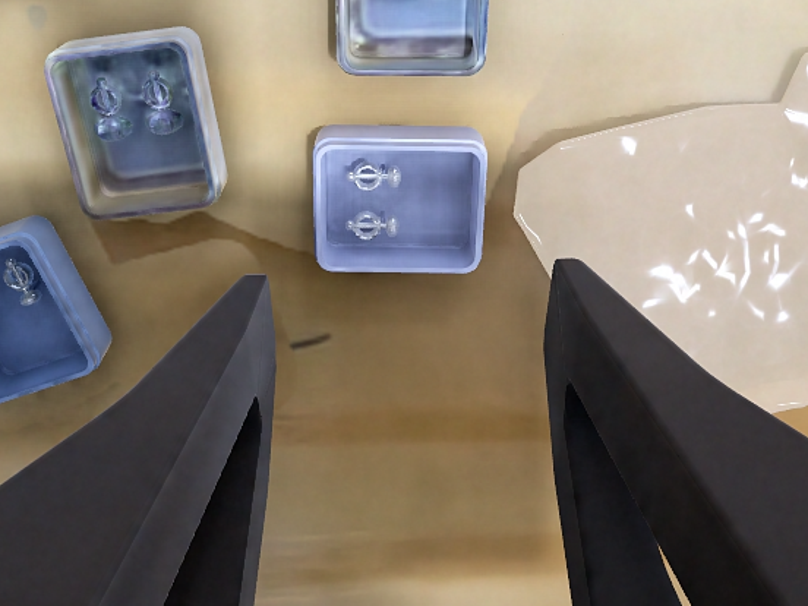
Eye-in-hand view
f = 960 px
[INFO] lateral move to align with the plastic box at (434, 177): 0.4 cm right
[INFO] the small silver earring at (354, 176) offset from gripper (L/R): 0.8 cm left
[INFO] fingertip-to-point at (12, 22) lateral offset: 5.6 cm left
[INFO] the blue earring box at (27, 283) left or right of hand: left
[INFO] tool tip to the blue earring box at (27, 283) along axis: 2.4 cm
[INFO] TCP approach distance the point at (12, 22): 4.1 cm
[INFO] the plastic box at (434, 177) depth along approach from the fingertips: 3.3 cm
